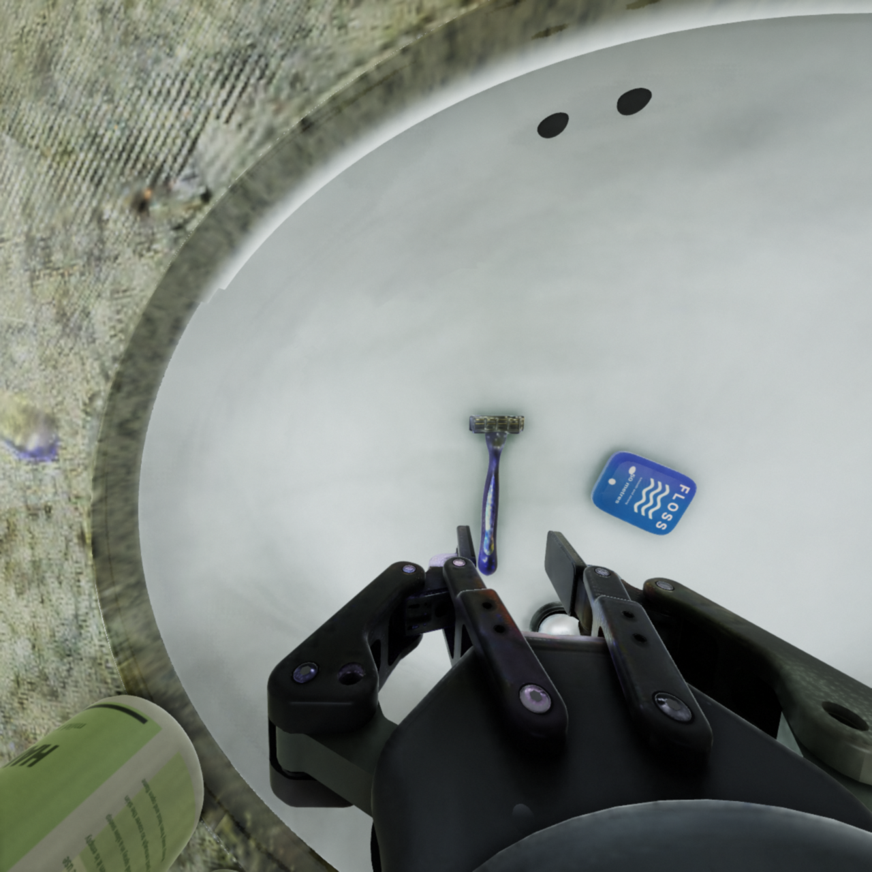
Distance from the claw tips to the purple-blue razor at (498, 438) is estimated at 7.9 cm.
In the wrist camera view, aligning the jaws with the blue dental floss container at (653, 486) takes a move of 10.1 cm to the right and 2.0 cm up.
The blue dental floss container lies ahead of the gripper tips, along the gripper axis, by 4.6 cm.
